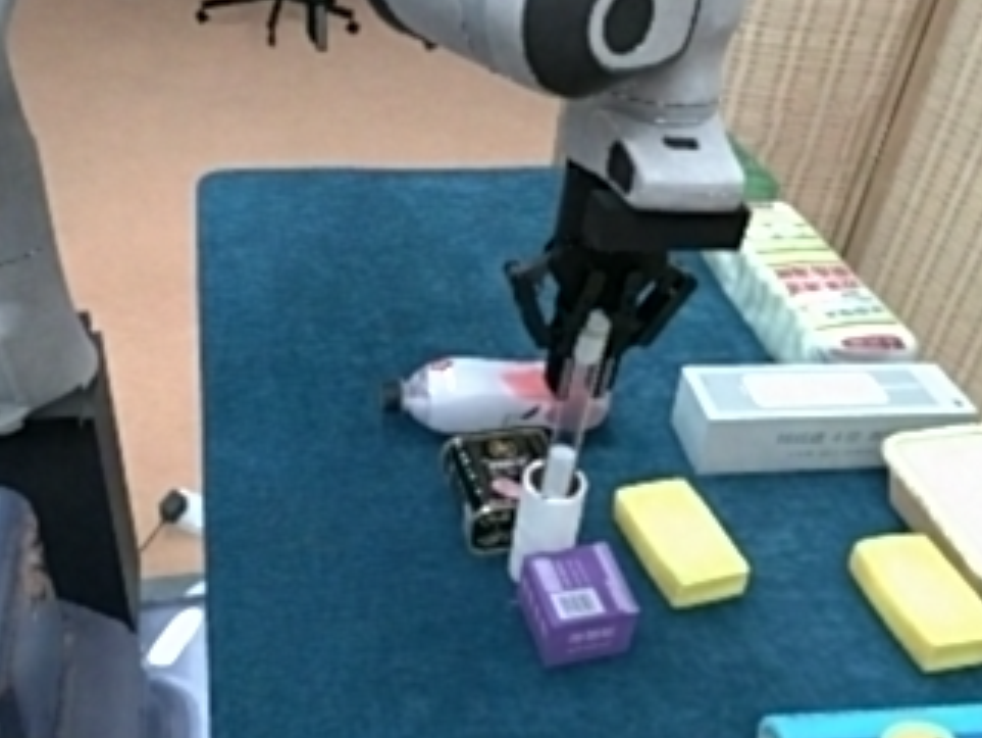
The estimated width of the purple box at x=555, y=592 is 3.2 inches.
Between the clear tube at x=567, y=436 and the white long box at x=827, y=414, the one lying at greater depth is the white long box.
The 3D distance between the purple box at x=555, y=592 and the yellow sponge at x=894, y=586 comes to 10.6 inches.
Relative to the camera, the purple box at x=555, y=592 sits at a depth of 28.6 inches.
